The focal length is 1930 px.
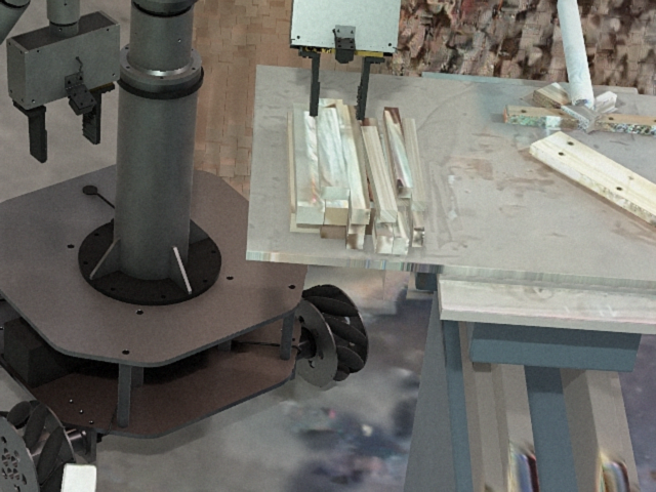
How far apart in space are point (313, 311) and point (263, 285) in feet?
0.642

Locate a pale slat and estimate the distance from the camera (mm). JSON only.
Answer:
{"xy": [417, 203], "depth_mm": 2554}

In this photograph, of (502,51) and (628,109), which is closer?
(628,109)

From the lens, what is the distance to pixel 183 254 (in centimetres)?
333.9

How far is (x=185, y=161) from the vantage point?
126.41 inches

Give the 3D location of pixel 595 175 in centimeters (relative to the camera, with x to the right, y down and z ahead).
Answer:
(37.6, -9.9, 272.4)

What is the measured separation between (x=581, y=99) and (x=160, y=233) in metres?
0.799

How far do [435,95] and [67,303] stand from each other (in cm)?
77.7

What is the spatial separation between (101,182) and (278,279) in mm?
418

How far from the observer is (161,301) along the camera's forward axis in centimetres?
328.0

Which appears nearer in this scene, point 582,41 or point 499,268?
point 499,268

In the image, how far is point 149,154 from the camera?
3173mm

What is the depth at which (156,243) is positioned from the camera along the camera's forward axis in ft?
10.759

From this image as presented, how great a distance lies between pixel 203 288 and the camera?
10.886 feet

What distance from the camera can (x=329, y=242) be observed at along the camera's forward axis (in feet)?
8.408

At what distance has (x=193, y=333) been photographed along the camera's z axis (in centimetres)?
323.2

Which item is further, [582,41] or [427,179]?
[582,41]

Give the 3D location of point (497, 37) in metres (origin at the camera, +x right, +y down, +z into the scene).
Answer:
(0.319, -0.393, 3.638)
